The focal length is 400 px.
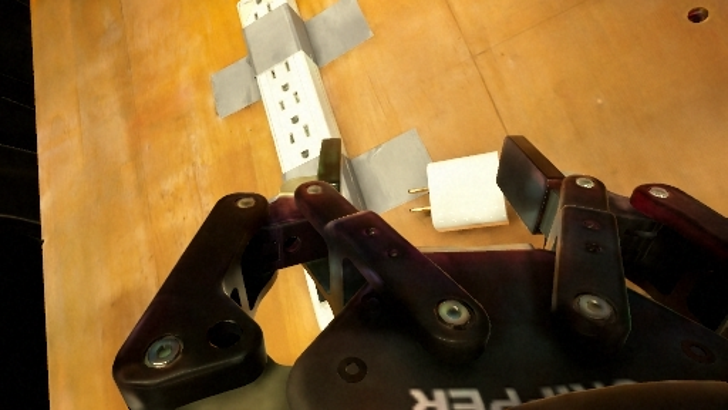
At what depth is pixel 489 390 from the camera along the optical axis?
0.064 metres

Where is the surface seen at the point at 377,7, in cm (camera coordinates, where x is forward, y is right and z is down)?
(31.1, 1.0, -15.2)

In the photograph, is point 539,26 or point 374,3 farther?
point 374,3

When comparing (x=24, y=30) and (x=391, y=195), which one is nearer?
(x=391, y=195)

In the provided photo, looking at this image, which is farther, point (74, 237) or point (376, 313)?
point (74, 237)

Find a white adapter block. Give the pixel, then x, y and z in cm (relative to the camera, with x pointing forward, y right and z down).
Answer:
[451,188], at (23.6, 5.1, -1.0)

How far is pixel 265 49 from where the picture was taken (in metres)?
0.309

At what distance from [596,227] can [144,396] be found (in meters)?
0.097

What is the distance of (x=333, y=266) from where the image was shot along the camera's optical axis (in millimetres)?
100

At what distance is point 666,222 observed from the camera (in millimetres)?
107

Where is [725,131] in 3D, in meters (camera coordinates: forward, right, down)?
(0.212, 0.191, -0.039)

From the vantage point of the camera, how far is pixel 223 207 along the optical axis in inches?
4.14

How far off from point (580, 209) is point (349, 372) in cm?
6.8

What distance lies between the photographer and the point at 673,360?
0.228 feet

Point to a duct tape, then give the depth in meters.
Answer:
[290, 36], 0.302 meters

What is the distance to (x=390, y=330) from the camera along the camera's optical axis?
0.246 feet

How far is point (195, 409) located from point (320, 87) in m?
0.263

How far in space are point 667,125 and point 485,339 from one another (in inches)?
8.84

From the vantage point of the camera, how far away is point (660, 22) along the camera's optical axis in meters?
0.233
